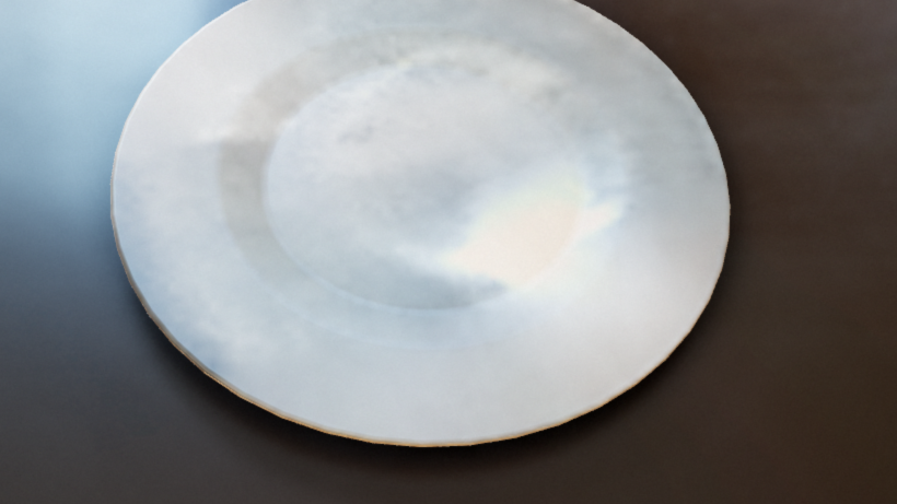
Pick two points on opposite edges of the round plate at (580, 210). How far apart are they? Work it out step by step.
True size ~ 16.6 cm
Opposite edges: (110, 205), (729, 205)
Size in pixels = 729 - 110 = 619 px
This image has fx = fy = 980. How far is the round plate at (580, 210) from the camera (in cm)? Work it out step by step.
Distance = focal length * true size / size in pixels = 980 * 16.6 / 619 = 26.3 cm
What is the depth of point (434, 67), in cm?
30.2
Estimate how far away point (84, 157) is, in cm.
27.8
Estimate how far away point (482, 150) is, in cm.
28.4
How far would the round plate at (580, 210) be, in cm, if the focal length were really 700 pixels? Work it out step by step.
Distance = focal length * true size / size in pixels = 700 * 16.6 / 619 = 18.8 cm
